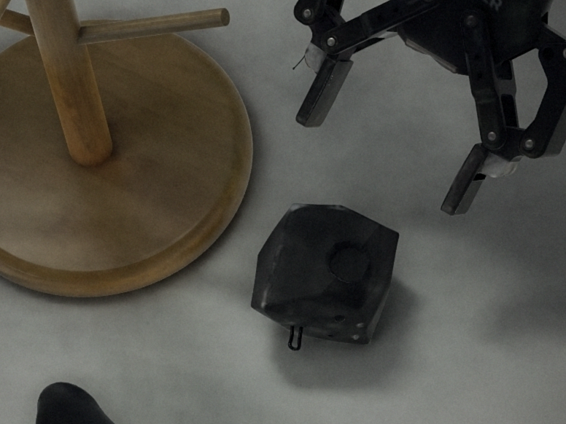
[request] Tell me if the small black box at pixel (306,262) is nearer to the camera than 1.7 m.
[reply] Yes
[request] How far is the small black box at pixel (306,262) away from the wooden holder at pixel (140,107)?
[reply] 0.15 m
[request] What's the 3D distance the spot at pixel (128,66) to the spot at pixel (163,174)?
[reply] 0.07 m
[request] I'm checking: the wooden holder at pixel (140,107) further than 3 m from the camera?
[reply] No
[request] So how far is the spot at pixel (83,285) from the spot at pixel (40,312)?
[reply] 0.03 m
